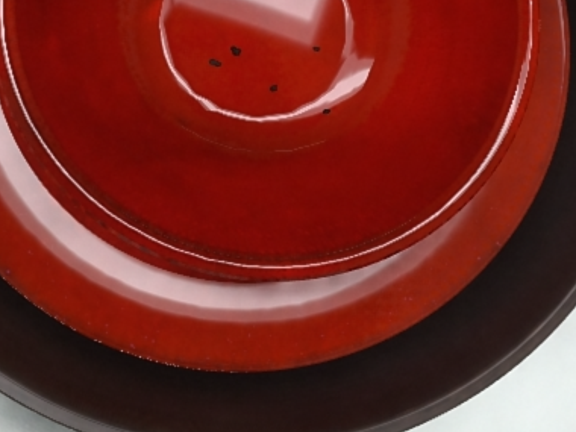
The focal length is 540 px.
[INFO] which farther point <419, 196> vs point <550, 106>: Point <550, 106>.
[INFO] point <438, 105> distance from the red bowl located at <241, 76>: 2.8 in.
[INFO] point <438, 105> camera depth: 7.1 in.
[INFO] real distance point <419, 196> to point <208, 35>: 3.7 in.
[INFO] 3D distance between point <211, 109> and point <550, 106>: 5.4 in.
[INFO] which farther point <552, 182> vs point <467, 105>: Point <552, 182>.
